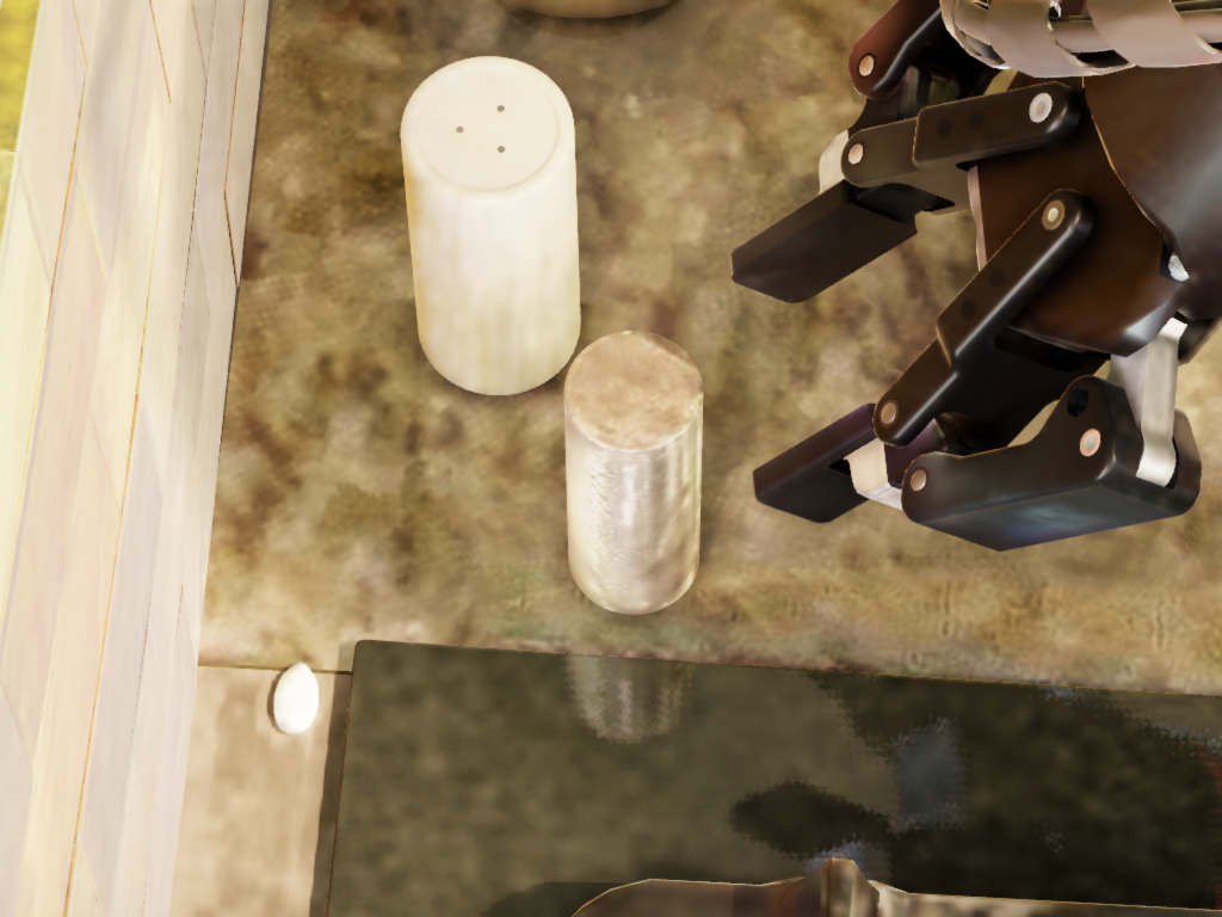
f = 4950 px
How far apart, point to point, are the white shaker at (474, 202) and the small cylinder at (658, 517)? 80 mm
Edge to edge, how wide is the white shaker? 37 mm
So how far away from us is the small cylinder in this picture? 1079 mm
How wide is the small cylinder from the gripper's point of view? 30 mm
